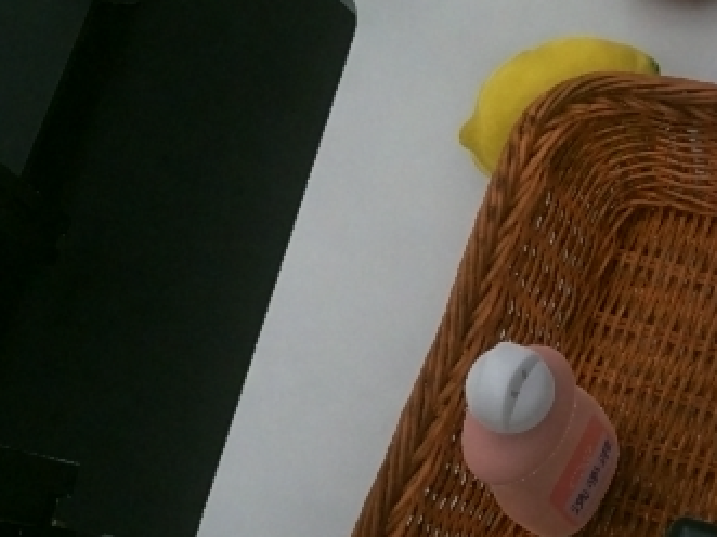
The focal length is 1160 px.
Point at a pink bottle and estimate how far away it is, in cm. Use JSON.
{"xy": [581, 462], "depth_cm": 41.5}
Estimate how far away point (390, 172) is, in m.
0.58
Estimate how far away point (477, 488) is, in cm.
45.4
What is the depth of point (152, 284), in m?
0.64
